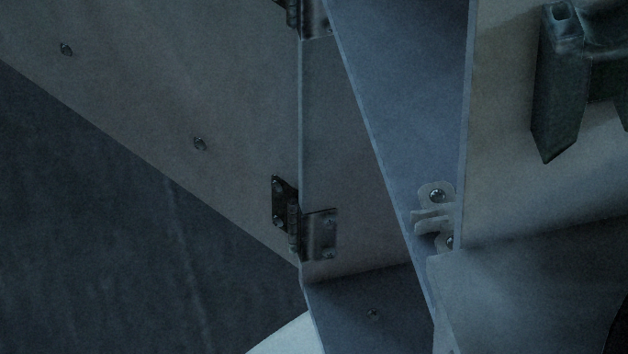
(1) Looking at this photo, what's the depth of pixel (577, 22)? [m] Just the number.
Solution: 1.12
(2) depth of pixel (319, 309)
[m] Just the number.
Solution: 1.67
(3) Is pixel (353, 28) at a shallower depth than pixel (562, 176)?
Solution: No.
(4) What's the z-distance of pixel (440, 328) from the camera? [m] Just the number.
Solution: 1.26
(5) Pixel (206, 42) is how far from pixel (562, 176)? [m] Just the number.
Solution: 0.42
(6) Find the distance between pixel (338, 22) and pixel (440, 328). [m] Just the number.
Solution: 0.20
